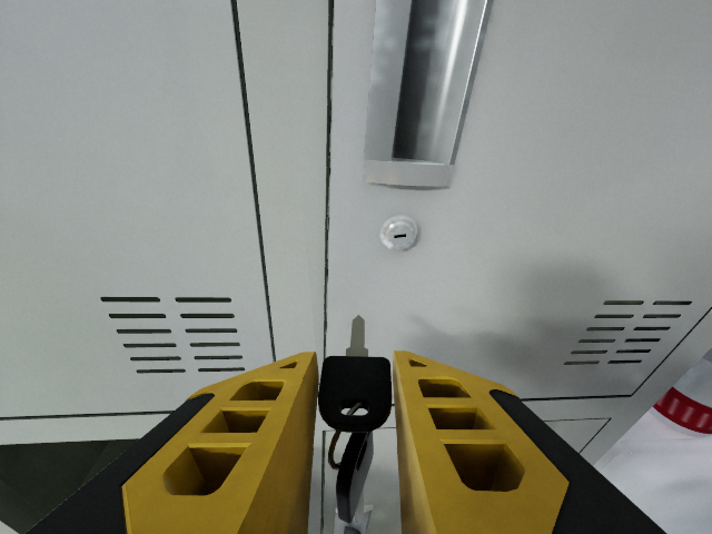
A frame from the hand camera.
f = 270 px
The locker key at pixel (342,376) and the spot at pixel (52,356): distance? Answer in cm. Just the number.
19
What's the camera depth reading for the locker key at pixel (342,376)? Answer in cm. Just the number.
8
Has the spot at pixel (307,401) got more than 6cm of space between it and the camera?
Yes.
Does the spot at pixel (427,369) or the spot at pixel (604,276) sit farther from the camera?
spot at pixel (604,276)
